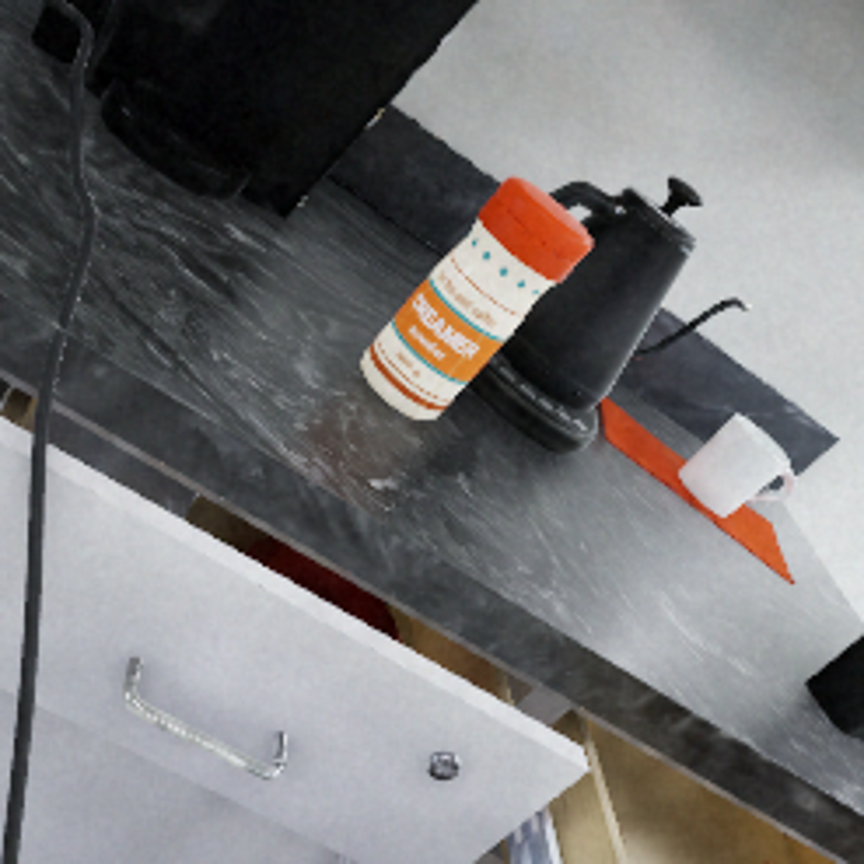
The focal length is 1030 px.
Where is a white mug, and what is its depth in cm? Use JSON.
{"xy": [732, 470], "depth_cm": 101.5}
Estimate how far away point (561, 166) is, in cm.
110.4
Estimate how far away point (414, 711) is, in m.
0.611
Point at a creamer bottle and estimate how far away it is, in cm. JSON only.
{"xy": [404, 376], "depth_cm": 71.7}
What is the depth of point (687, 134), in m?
1.083
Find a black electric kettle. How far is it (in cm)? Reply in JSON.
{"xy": [606, 323], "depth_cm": 85.7}
